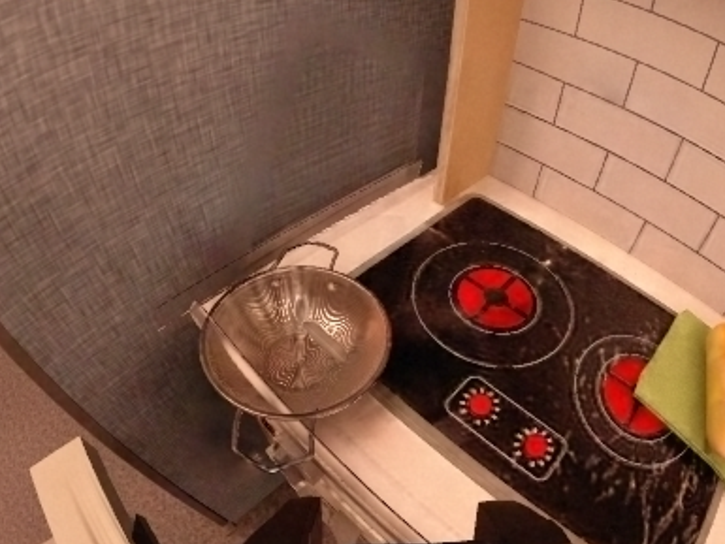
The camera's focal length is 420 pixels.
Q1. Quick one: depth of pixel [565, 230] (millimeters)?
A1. 320 mm

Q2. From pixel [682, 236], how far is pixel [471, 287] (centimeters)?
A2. 17.6 cm

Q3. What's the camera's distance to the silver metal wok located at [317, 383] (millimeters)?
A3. 223 mm

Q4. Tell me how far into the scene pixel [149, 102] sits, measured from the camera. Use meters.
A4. 0.234 m

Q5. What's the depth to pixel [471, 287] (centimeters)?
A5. 27.1 cm

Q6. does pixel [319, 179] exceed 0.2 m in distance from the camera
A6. yep

